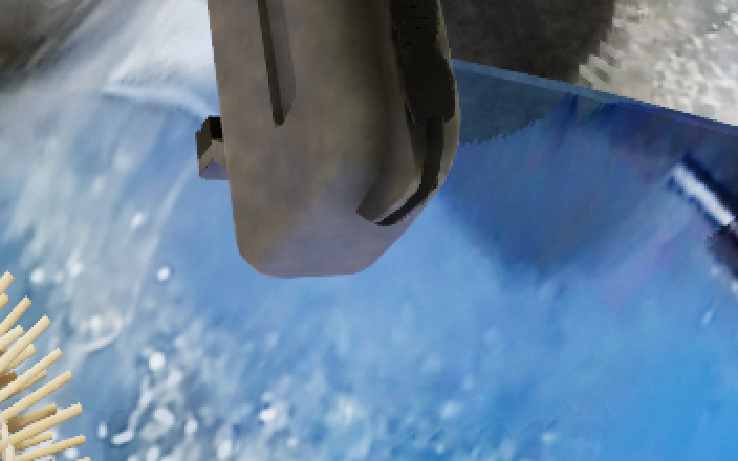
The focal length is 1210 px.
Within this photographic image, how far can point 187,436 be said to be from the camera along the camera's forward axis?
1.954 feet

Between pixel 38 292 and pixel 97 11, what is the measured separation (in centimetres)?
14.5

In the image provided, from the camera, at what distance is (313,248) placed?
0.309 metres

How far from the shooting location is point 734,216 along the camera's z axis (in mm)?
536

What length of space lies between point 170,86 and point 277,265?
0.269 meters

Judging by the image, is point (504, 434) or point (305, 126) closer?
point (305, 126)

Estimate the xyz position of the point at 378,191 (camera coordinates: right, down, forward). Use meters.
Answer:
(0.002, -0.009, 0.284)

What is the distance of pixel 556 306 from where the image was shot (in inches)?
22.52

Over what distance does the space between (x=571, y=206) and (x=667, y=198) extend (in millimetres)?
44

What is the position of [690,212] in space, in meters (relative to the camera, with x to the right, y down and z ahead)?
(0.145, -0.008, 0.538)

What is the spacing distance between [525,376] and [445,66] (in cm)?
33.7

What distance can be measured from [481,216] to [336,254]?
261mm

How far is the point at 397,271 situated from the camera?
58.6 centimetres

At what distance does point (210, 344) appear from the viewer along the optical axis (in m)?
0.599

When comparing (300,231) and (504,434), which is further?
(504,434)

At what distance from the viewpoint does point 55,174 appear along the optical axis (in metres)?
0.595

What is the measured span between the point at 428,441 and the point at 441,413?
0.047 feet

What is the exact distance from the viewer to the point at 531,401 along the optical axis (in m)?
0.583

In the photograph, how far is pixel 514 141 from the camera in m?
0.546

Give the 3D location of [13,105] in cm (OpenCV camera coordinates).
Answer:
(-17.1, -6.0, 58.7)
